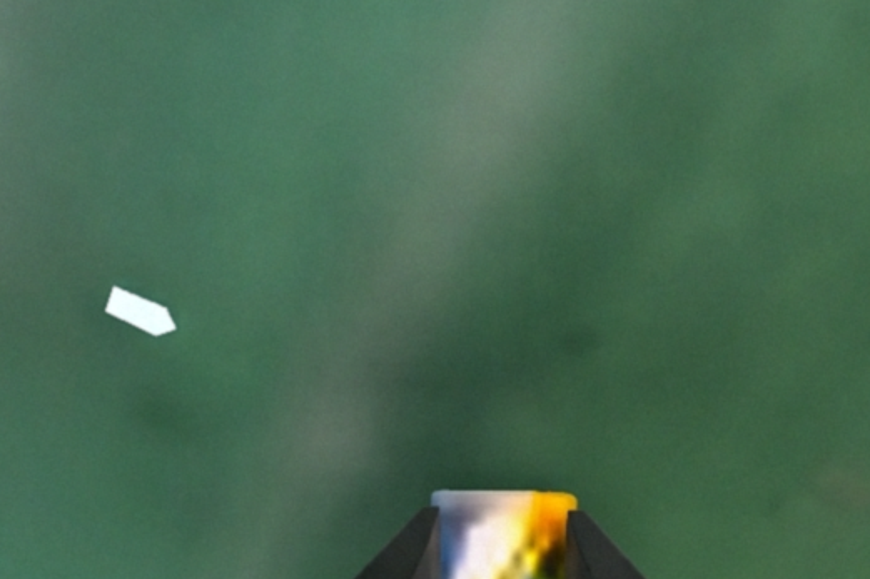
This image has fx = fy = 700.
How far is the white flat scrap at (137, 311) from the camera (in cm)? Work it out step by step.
Physical size ≈ 1.3 cm
Edges: (108, 299), (176, 328)
Size in pixels = √((176 - 108)² + (328 - 299)²) = 74 px
Depth = focal length × physical size / size in pixels = 700 × 1.3 / 74 = 12.3 cm
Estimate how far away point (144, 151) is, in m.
0.124
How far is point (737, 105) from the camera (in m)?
0.120
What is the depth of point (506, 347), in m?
0.134
